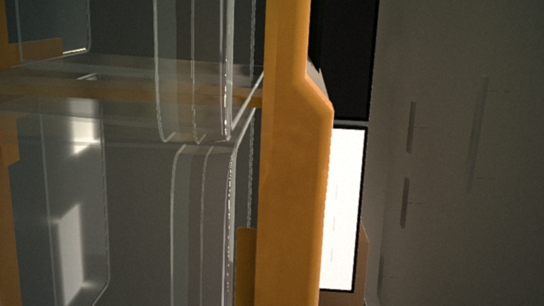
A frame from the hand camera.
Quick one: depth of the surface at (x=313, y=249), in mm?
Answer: Approximately 151 millimeters.
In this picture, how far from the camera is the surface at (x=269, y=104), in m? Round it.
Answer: It's roughly 0.14 meters from the lens.
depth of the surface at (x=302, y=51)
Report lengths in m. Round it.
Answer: Approximately 0.13 meters.
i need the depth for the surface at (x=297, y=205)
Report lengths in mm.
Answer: The camera is 147 millimeters from the surface at (x=297, y=205).
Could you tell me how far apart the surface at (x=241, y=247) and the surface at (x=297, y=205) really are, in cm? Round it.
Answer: I get 3 centimeters.
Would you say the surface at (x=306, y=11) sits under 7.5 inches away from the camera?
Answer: yes
